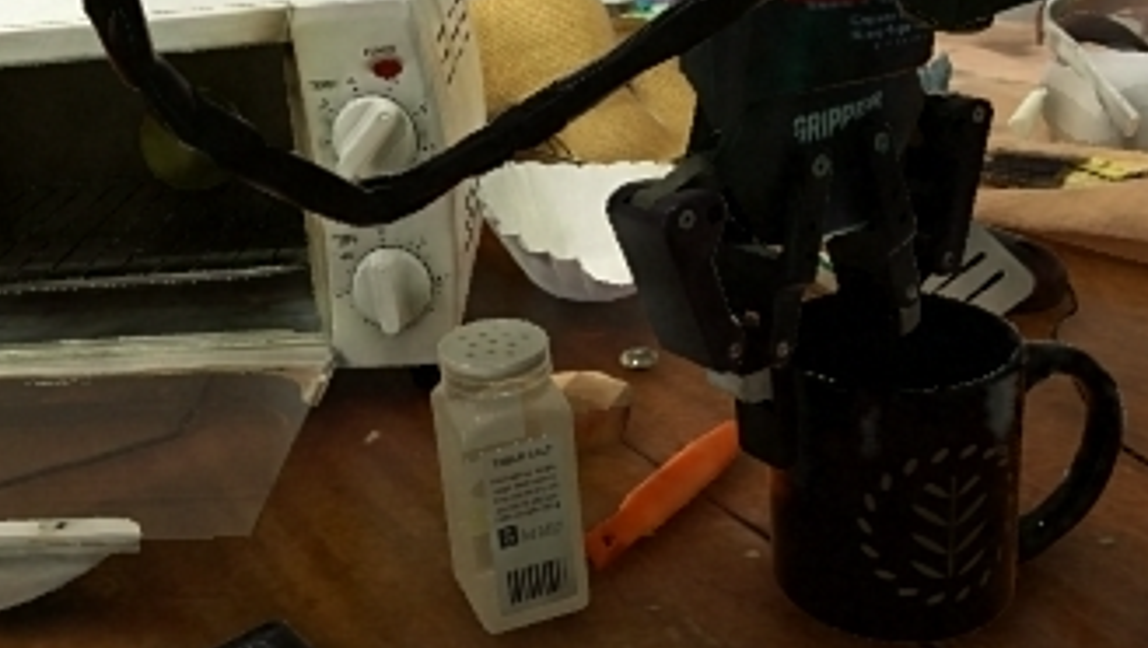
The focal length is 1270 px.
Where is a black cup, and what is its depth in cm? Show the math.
Position in the image: (936, 446)
Opposite edges: (904, 643), (976, 304)
Size in the image = sqrt((976 - 904)**2 + (643 - 304)**2) = 347 px
Physical size ~ 11.9 cm
Distance from the camera = focal length * physical size / size in the image = 1270 * 11.9 / 347 = 43.6 cm
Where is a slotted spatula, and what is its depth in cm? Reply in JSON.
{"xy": [624, 523], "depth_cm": 49.6}
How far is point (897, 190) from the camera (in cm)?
38.4
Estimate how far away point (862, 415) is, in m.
0.400
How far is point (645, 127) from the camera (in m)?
0.882
